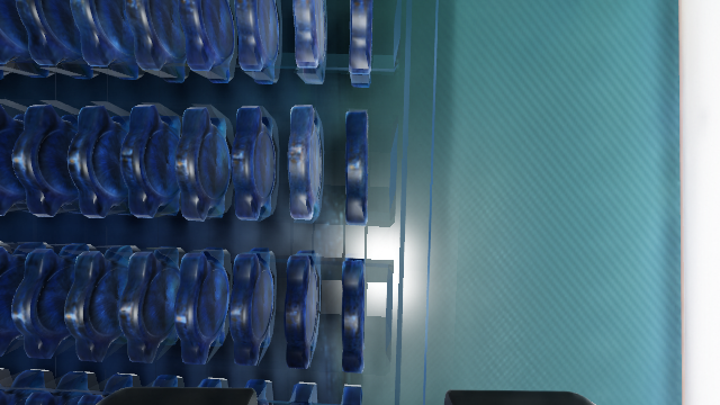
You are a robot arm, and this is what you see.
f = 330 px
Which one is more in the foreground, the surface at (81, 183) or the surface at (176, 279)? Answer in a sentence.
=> Looking at the surface at (81, 183) and the surface at (176, 279), the camera sits closer to the surface at (81, 183).
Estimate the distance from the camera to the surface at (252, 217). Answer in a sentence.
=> The estimated depth of the surface at (252, 217) from the camera is 13.0 centimetres.
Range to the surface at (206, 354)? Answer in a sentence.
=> Seen from the camera, the surface at (206, 354) lies at a depth of 13.4 centimetres.
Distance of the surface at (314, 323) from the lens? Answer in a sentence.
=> The surface at (314, 323) is at a depth of 14.7 centimetres.
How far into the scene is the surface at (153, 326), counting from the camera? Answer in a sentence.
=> Measured from the camera, the surface at (153, 326) is 13.4 centimetres away.
